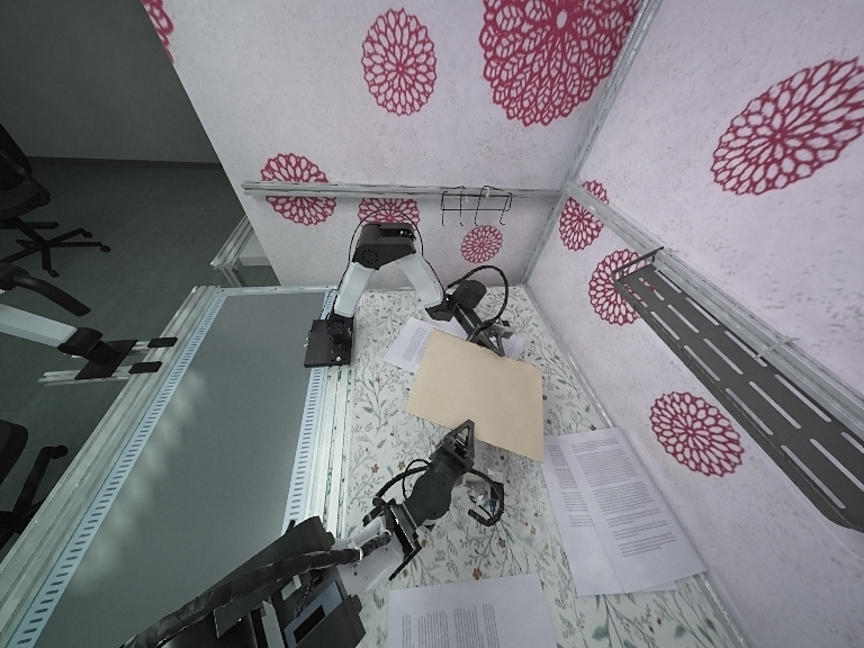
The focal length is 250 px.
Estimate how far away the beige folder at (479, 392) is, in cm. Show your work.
Actual size: about 31.1 cm
Opposite edges: (418, 370), (543, 416)
Apparent size = sqrt((543 - 418)^2 + (416 - 370)^2) = 133 px
Distance from the camera = focal length * actual size / apparent size = 250 * 31.1 / 133 = 58.5 cm
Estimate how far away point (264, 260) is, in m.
1.117
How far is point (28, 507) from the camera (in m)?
0.973
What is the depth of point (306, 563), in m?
0.181
